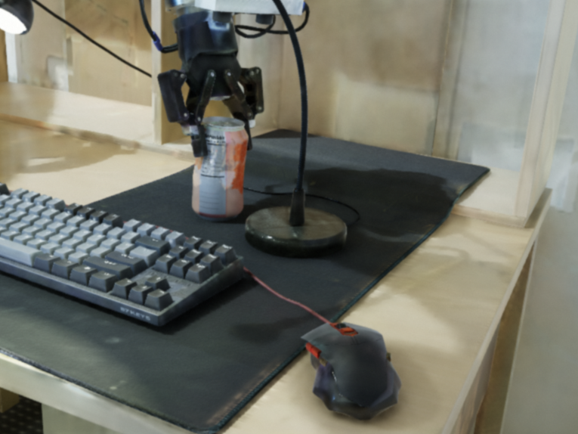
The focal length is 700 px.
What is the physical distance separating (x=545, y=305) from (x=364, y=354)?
2.657 ft

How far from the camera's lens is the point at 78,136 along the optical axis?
1.246 m

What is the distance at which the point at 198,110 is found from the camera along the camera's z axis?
0.834 meters

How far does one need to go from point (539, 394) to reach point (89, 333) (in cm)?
95.8

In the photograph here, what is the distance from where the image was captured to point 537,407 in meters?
1.295

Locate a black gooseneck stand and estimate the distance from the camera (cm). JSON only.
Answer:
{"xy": [306, 230], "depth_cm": 80.6}

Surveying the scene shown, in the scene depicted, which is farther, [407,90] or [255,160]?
[407,90]

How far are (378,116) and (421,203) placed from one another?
31.7 centimetres

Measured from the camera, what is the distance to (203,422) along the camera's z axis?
0.500 metres

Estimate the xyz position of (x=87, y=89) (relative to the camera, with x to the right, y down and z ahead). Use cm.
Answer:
(-43.3, -27.3, 152.3)

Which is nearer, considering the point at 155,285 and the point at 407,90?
the point at 155,285

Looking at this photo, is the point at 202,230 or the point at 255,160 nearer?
the point at 202,230

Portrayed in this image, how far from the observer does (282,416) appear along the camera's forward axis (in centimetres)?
51.7

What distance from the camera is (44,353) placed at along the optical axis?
0.577 metres

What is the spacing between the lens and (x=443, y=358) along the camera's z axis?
607mm

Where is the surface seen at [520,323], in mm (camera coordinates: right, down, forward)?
(371, 171, 1107)

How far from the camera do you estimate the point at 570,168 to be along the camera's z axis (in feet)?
3.783

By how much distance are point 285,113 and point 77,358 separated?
0.828m
